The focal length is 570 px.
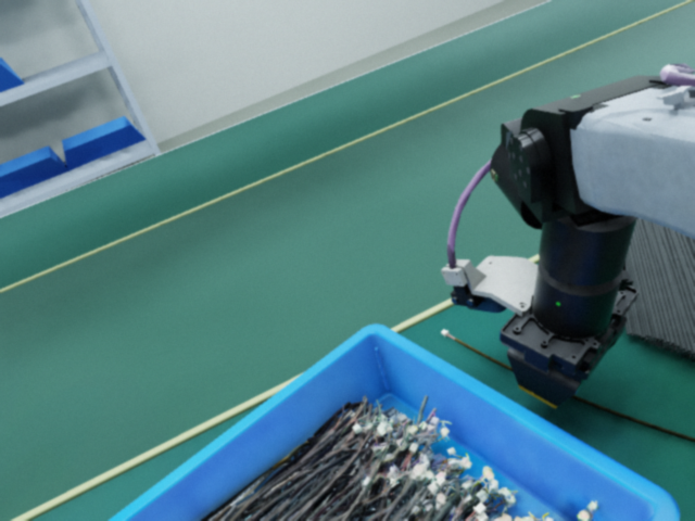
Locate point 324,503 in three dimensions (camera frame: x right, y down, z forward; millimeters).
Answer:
(-18, 188, 440)

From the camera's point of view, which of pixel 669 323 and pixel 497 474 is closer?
pixel 497 474

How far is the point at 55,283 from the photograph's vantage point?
950 mm

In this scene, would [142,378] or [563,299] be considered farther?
[142,378]

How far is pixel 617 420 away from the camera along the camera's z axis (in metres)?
0.47

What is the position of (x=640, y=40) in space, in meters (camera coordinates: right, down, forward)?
(0.607, -0.456, 1.178)

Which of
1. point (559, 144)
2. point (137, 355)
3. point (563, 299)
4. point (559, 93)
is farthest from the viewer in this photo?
point (559, 93)

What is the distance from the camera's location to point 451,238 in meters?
0.47

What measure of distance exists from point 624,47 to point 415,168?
58.0 cm

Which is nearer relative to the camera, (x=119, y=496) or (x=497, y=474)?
(x=497, y=474)

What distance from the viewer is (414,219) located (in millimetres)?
821

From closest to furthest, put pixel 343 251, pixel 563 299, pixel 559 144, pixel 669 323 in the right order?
1. pixel 559 144
2. pixel 563 299
3. pixel 669 323
4. pixel 343 251

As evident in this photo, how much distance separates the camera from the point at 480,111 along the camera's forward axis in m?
1.09

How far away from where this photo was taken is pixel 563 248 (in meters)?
0.37

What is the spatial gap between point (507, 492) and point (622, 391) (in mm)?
153

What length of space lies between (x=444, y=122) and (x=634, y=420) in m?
0.74

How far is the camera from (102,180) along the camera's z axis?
4.376 ft

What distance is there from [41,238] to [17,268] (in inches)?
4.33

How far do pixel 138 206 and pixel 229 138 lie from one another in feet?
1.02

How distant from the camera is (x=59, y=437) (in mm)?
632

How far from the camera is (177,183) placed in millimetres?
1190

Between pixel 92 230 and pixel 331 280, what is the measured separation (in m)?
0.59

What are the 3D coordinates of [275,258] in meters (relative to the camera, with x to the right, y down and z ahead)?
(-0.106, -0.002, 0.832)
